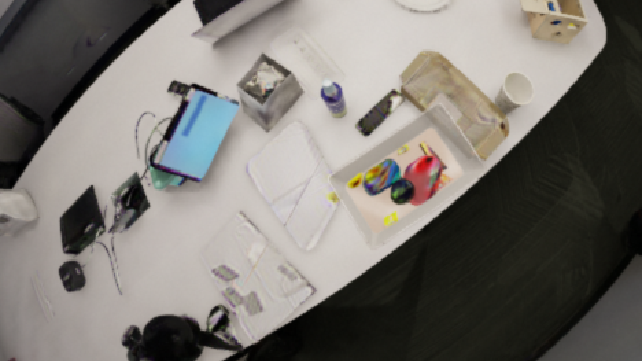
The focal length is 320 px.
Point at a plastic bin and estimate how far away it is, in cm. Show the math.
Position in the image: (460, 162)
Opposite edges: (381, 138), (431, 212)
Size in the image = sqrt((431 - 381)**2 + (212 - 138)**2) = 89 px
Physical size ~ 20.0 cm
Depth = focal length * physical size / size in the image = 320 * 20.0 / 89 = 71.9 cm
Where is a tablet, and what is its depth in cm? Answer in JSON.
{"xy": [199, 107], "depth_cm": 79.6}
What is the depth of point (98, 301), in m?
0.985
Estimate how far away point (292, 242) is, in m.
0.850
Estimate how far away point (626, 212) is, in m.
1.183
